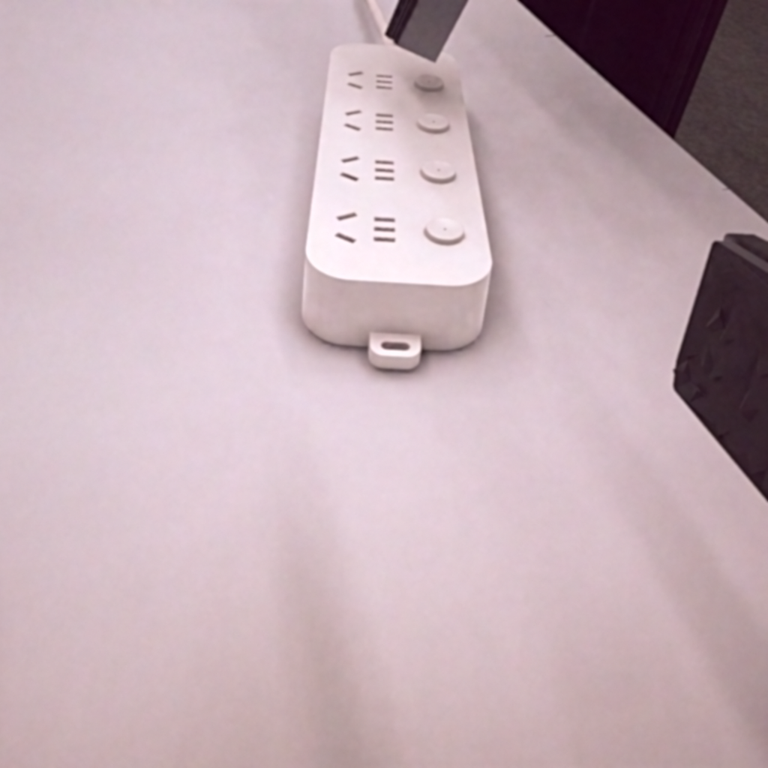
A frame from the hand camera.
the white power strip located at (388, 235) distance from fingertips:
16.6 cm
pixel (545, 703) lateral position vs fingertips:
right by 4.6 cm
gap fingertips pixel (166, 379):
16.2 cm
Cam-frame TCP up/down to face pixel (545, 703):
down
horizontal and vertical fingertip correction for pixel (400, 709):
right by 1.0 cm, down by 11.7 cm
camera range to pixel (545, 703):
17.5 cm
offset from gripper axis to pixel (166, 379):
left by 6.7 cm, down by 7.6 cm
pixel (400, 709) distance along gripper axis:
2.5 cm
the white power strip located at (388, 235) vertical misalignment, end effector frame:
down by 3.6 cm
